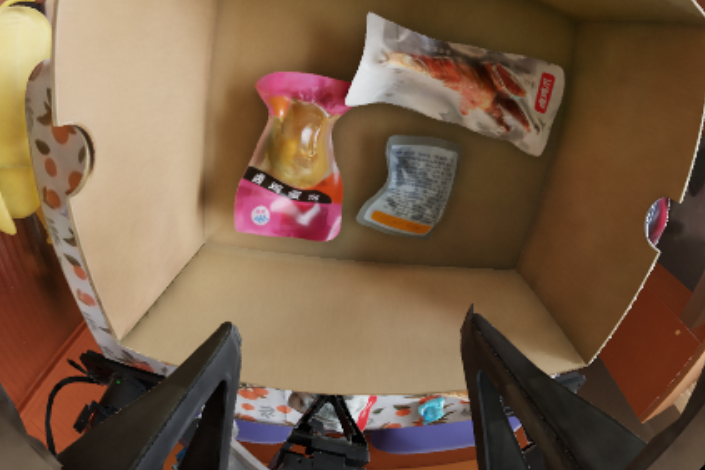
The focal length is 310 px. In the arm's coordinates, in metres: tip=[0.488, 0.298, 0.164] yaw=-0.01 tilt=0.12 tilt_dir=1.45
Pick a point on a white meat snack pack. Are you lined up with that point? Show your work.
White meat snack pack: at (524, 112)
Where the gripper would land: (346, 183)
Gap right in the picture ≈ 0.129 m
Gap up in the picture ≈ 0.058 m
Picture right, in the arm's axes = (cos(yaw), sin(yaw)) = (cos(-0.01), sin(-0.01)) = (1.000, -0.010)
Picture up, in the arm's axes = (-sin(yaw), cos(yaw)) = (0.010, 1.000)
Move = gap right · picture right + gap up · picture up = 0.129 · (1.000, -0.010) + 0.058 · (0.010, 1.000) = (0.130, 0.057) m
New position = tip + move = (0.488, 0.298) + (0.130, 0.057) = (0.618, 0.355) m
Distance to move = √(0.130² + 0.057²) = 0.142 m
Lined up (within 0.02 m)? 0.142 ≥ 0.02, so no
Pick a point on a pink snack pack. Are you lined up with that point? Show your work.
Pink snack pack: at (285, 174)
Where the gripper would land: (346, 183)
Gap right in the picture ≈ -0.039 m
Gap up in the picture ≈ 0.019 m
Picture right, in the arm's axes = (cos(yaw), sin(yaw)) = (cos(-0.01), sin(-0.01)) = (1.000, -0.010)
Picture up, in the arm's axes = (-sin(yaw), cos(yaw)) = (0.010, 1.000)
Move = gap right · picture right + gap up · picture up = -0.039 · (1.000, -0.010) + 0.019 · (0.010, 1.000) = (-0.039, 0.019) m
New position = tip + move = (0.488, 0.298) + (-0.039, 0.019) = (0.449, 0.317) m
Distance to move = √((-0.039)² + 0.019²) = 0.043 m
Lined up (within 0.02 m)? 0.043 ≥ 0.02, so no
